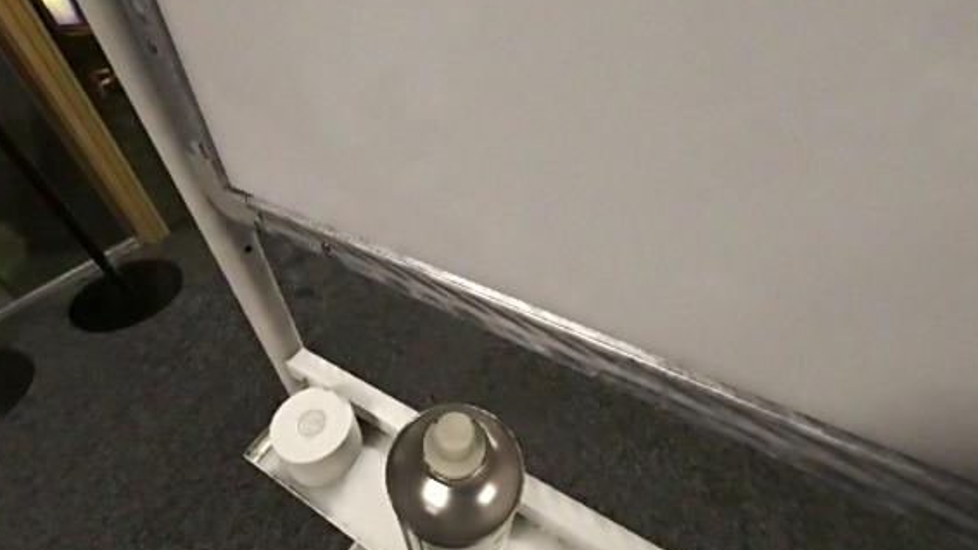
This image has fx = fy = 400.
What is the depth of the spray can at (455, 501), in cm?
17.7
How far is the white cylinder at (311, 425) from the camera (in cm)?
31.9
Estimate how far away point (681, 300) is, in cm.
11.9
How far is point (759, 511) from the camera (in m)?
0.90
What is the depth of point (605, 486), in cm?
94.1
